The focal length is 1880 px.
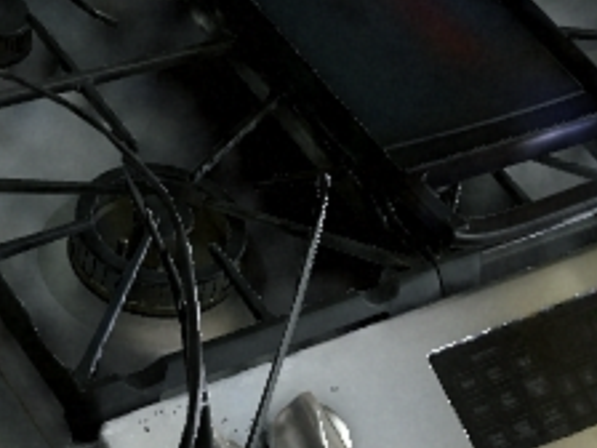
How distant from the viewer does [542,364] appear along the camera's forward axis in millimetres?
1278

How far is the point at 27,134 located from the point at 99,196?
114 mm

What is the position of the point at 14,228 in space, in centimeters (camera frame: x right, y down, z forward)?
(-19.4, 0.3, 132.0)

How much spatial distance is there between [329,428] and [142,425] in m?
0.112

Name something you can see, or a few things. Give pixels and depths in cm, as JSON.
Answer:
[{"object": "range knob", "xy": [297, 430], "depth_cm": 116.0}]

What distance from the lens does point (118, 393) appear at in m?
1.142

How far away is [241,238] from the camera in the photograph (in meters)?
1.300

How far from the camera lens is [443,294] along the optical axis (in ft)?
4.202

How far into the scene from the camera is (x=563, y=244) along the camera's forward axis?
1374 mm

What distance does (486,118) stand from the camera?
53.65 inches

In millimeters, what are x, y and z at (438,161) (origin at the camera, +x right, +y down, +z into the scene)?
(96, -43, 1296)

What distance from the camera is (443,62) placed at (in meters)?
1.400

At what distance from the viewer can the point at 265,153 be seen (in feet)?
4.695
